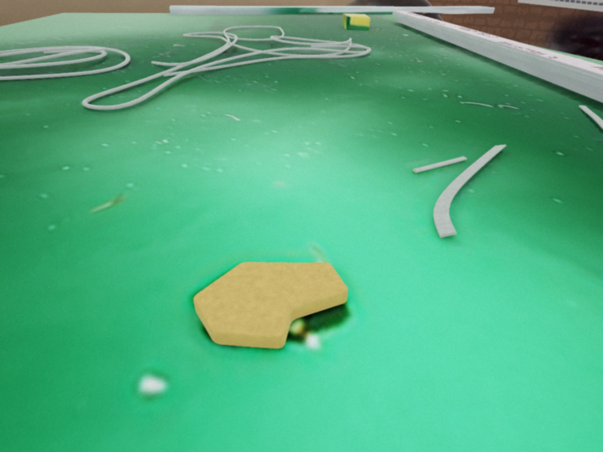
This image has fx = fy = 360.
If I'm looking through this camera, how far away is the small yellow sponge block seen at x=355, y=22? Give it in cm. A rough figure will do.
approximately 92 centimeters
Would you say the small yellow sponge scrap seen at x=303, y=289 is behind the long white trim profile seen at x=585, y=75, depth-wise, from the camera's view? (Y/N)
N
What distance is the coiled white strips seen at x=135, y=101 from the camera at? Give it in cm. A rough figure will do.
approximately 36 centimeters
Which is farther away in this picture, the surface at x=602, y=122 or the curved pale shaving seen at x=442, y=213?
the surface at x=602, y=122
